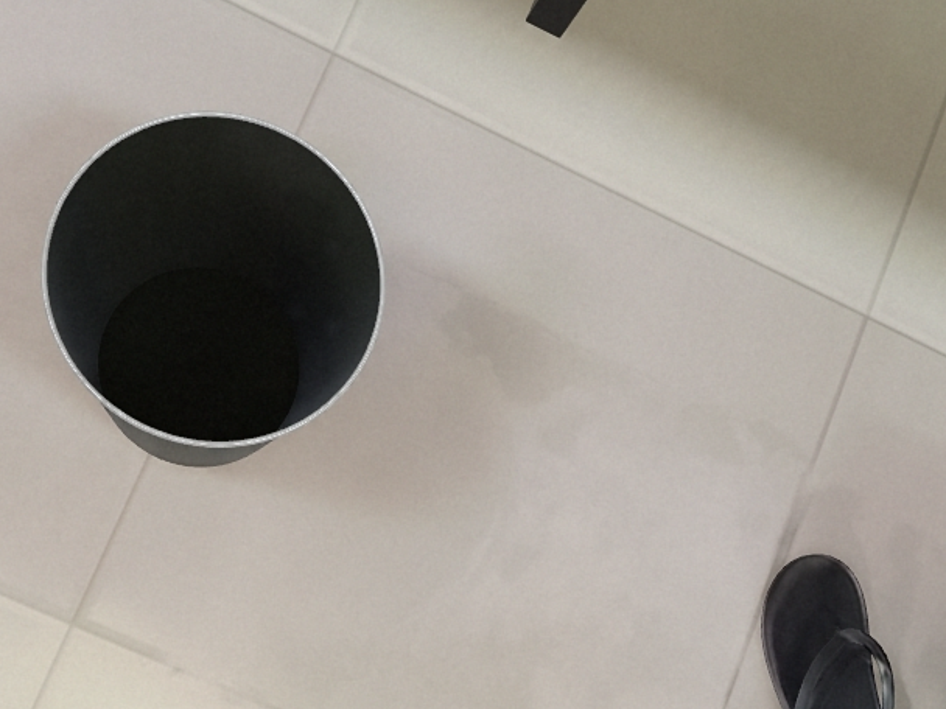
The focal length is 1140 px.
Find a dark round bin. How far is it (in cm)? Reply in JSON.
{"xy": [209, 336], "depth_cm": 107.2}
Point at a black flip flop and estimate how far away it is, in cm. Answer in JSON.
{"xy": [837, 652], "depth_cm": 112.8}
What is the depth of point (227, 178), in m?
0.897
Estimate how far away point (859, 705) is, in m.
1.127
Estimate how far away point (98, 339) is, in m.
1.045
